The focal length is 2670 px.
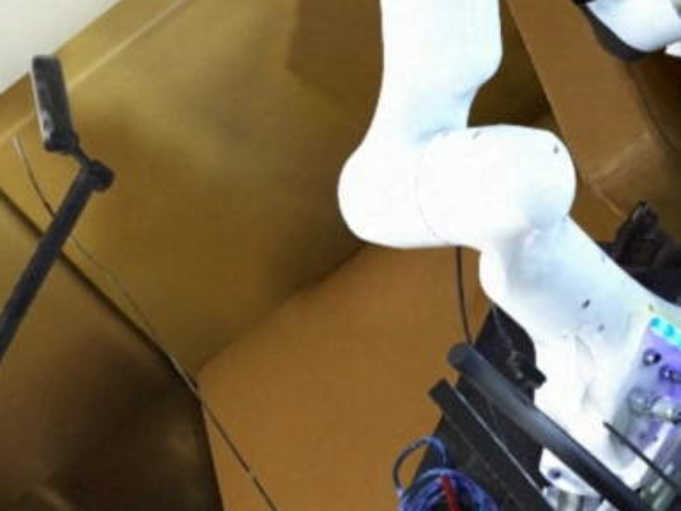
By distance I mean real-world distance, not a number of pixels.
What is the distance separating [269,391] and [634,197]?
767 mm

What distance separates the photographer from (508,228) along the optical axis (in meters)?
2.46

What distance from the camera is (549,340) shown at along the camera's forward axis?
2.63 meters

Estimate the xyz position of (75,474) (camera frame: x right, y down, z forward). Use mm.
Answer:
(-385, 319, 3879)

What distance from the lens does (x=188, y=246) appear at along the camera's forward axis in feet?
12.29

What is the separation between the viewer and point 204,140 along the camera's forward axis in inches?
144.44

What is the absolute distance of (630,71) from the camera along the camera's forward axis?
318.2 cm

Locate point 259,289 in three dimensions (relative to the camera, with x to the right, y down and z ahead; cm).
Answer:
(-11.5, 4.8, 378.7)

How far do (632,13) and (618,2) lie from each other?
1.9 centimetres

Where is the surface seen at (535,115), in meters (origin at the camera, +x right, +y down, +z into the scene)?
(0.267, -0.192, 3.664)

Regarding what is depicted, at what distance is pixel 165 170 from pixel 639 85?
2.625ft

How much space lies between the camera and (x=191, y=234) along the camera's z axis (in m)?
3.74

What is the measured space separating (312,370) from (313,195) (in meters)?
0.25

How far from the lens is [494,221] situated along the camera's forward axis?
245.5cm

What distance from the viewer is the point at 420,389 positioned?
11.462 feet

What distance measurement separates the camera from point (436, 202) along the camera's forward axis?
248.3cm

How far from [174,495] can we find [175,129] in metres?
0.51
